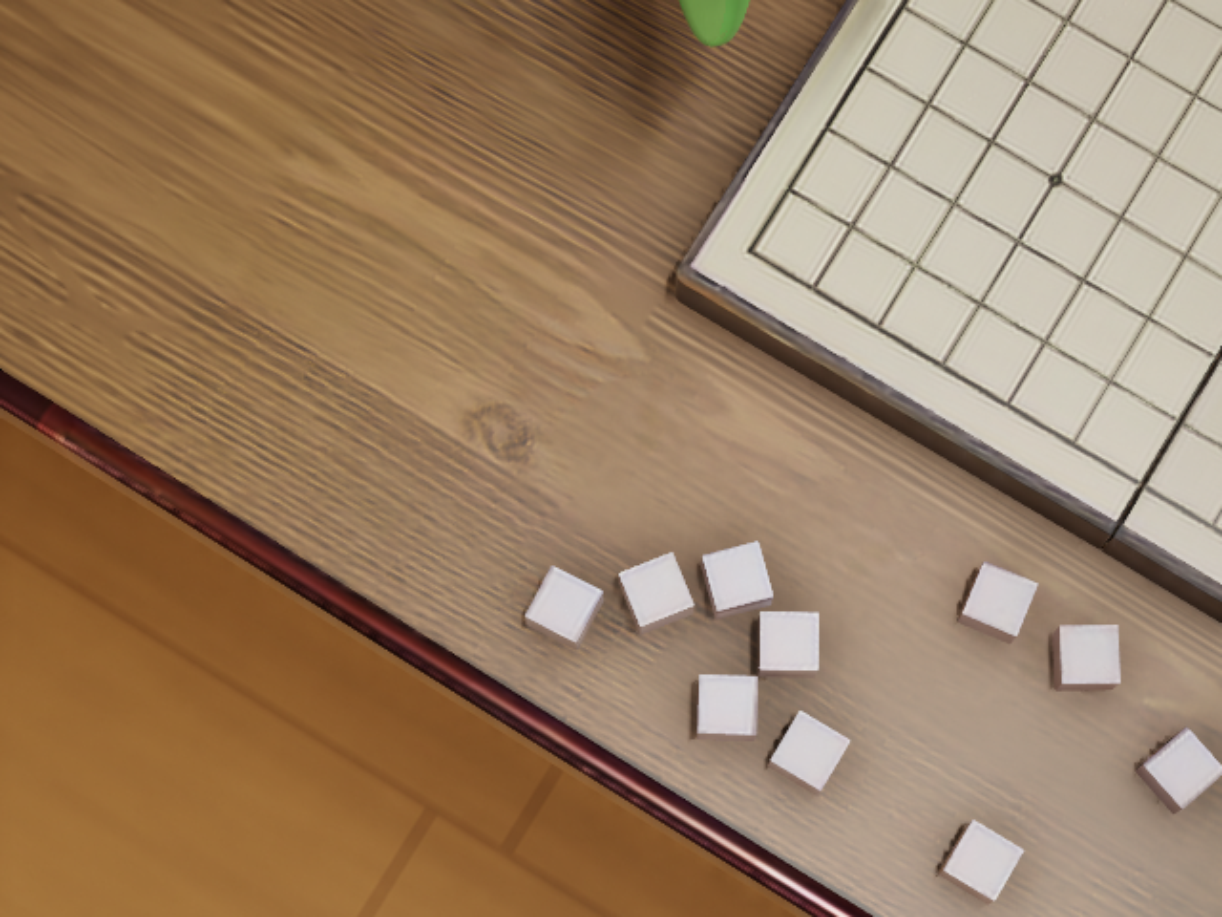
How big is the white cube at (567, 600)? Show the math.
True size: about 1.2 cm
Opposite edges: (549, 635), (579, 579)
Size in the image = sqrt((579 - 549)^2 + (635 - 579)^2) = 64 px
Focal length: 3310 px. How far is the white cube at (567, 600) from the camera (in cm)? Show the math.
Distance from the camera = focal length * true size / size in the image = 3310 * 1.2 / 64 = 62.1 cm
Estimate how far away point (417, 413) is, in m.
0.624
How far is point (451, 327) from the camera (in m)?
0.627
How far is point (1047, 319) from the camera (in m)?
0.610
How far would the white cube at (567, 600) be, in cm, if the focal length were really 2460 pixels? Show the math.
Distance from the camera = focal length * true size / size in the image = 2460 * 1.2 / 64 = 46.1 cm
